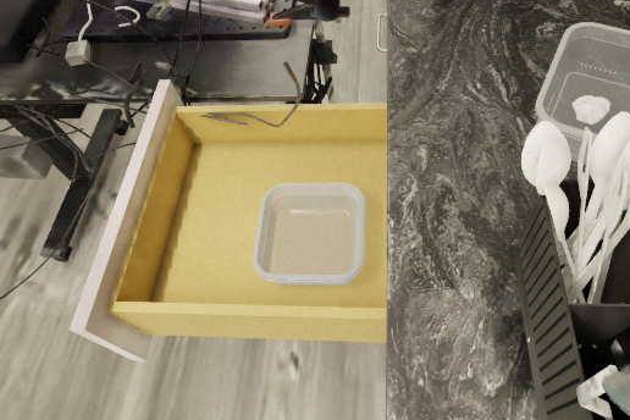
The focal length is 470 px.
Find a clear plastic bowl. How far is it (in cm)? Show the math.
Position in the image: (332, 233)
Edges: (256, 233), (365, 233)
Size in pixels = 365 - 256 = 109 px
Real size ≈ 14.9 cm
Depth = focal length × real size / size in pixels = 470 × 14.9 / 109 = 64.2 cm
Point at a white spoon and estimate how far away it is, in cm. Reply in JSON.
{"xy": [562, 213], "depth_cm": 32.5}
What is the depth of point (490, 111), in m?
0.60
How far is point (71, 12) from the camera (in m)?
0.98
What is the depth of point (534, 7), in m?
0.69
